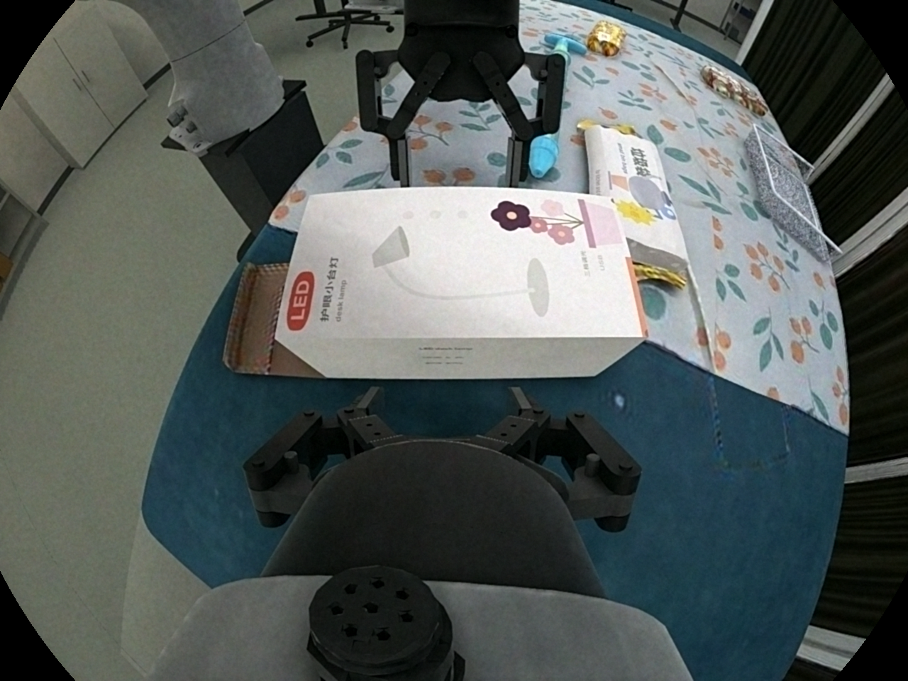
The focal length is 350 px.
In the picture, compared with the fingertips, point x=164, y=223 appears higher.
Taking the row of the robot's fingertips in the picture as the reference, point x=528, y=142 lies above it.
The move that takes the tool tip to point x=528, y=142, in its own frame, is 0.057 m to the right, 0.170 m up and 0.043 m forward.
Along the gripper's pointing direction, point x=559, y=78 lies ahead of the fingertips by 0.014 m.
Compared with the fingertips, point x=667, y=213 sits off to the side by 0.202 m to the right.
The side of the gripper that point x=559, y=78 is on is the right.
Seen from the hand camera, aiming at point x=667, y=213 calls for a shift up.
